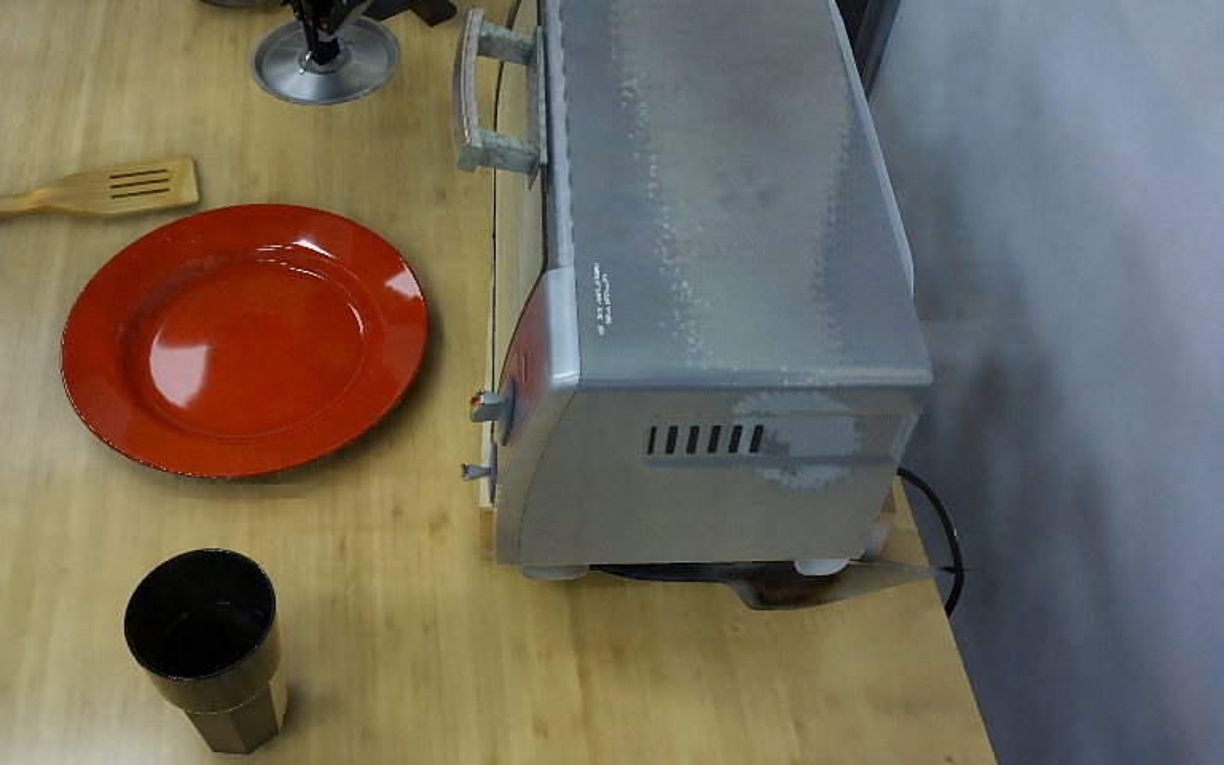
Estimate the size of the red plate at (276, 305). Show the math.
True size ≈ 25.7 cm
Edge pixels: (62, 377), (426, 304)
Apparent size = √((426 − 62)² + (377 − 304)²) = 371 px
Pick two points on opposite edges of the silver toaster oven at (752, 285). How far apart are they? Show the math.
True size ≈ 25.1 cm
Edge pixels: (491, 291), (913, 282)
Apparent size = √((913 − 491)² + (291 − 282)²) = 422 px
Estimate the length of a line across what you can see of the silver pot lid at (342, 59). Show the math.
True size ≈ 12.0 cm
Edge pixels: (250, 64), (399, 57)
Apparent size = √((399 − 250)² + (64 − 57)²) = 149 px
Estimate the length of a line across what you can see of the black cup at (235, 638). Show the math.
True size ≈ 7.4 cm
Edge pixels: (158, 691), (277, 610)
Apparent size = √((277 − 158)² + (691 − 610)²) = 144 px
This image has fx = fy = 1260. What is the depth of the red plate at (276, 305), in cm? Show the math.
Depth = focal length × true size ÷ apparent size = 1260 × 25.7 ÷ 371 = 87.3 cm
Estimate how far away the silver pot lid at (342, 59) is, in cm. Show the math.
Depth = focal length × true size ÷ apparent size = 1260 × 12.0 ÷ 149 = 101.5 cm
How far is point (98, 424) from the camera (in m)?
0.85
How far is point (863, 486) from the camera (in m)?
0.70
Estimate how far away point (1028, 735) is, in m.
1.15
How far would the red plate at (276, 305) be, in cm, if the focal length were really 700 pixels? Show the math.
Depth = focal length × true size ÷ apparent size = 700 × 25.7 ÷ 371 = 48.5 cm
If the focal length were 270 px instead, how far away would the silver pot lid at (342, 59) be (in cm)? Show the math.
Depth = focal length × true size ÷ apparent size = 270 × 12.0 ÷ 149 = 21.7 cm
